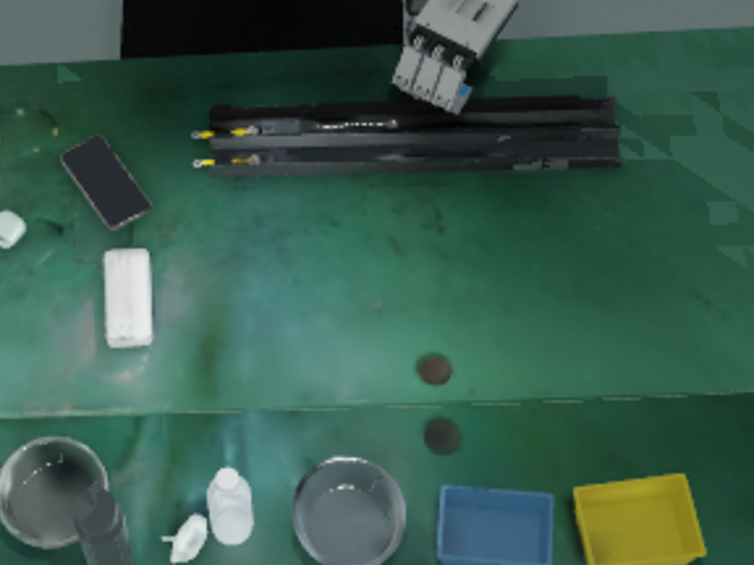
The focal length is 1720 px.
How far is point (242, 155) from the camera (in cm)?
258.4
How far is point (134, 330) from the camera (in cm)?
245.7
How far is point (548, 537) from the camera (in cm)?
224.6
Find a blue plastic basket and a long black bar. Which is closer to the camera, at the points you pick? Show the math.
Blue plastic basket: pixel (527, 532), depth ~ 230.2 cm
Long black bar: pixel (514, 116), depth ~ 257.0 cm
Compare the depths: 230.2 < 257.0
Closer to the camera: blue plastic basket
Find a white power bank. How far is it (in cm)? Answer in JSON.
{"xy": [119, 278], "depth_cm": 249.4}
